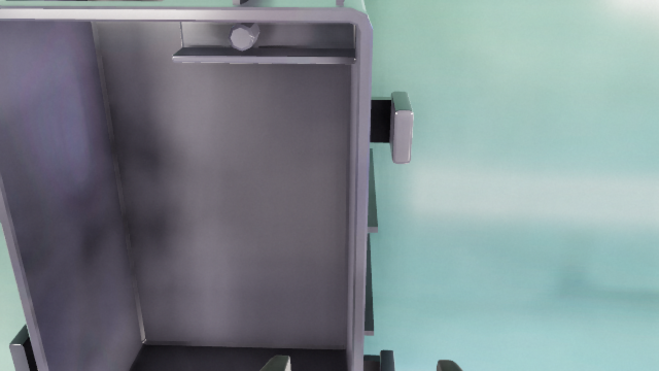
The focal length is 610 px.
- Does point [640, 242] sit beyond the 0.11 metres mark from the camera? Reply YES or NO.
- YES
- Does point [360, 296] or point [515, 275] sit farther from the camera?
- point [515, 275]
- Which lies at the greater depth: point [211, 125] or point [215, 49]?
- point [211, 125]
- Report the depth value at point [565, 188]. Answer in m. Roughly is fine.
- about 0.18 metres
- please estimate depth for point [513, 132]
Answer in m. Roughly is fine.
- about 0.17 metres
